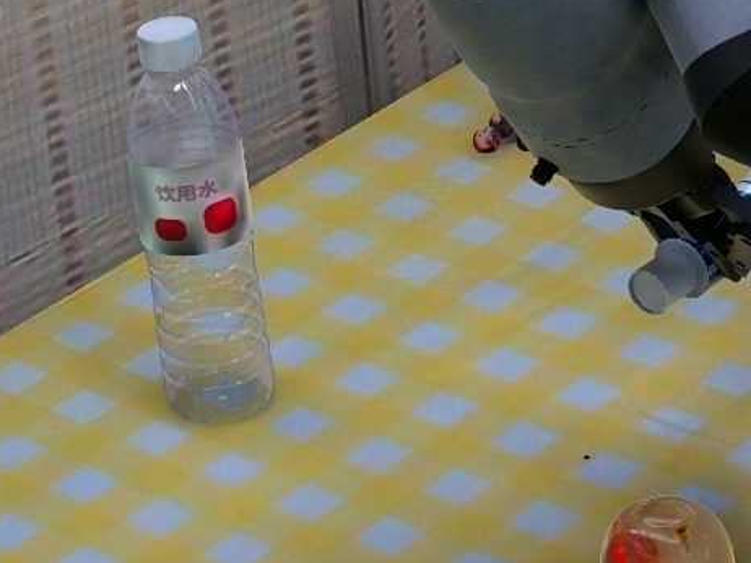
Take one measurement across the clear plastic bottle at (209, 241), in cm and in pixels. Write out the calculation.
Real size ≈ 5.8 cm
Edges: (144, 251), (251, 236)
Size in the image = sqrt((251 - 144)^2 + (251 - 236)^2) = 108 px
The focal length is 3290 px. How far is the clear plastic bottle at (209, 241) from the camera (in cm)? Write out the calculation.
Depth = focal length * real size / size in the image = 3290 * 5.8 / 108 = 176.7 cm
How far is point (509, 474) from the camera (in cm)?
171.5
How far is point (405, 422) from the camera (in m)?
1.771
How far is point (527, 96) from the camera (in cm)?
142.1
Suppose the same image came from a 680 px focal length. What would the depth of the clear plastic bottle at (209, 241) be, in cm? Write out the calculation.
Depth = focal length * real size / size in the image = 680 * 5.8 / 108 = 36.5 cm
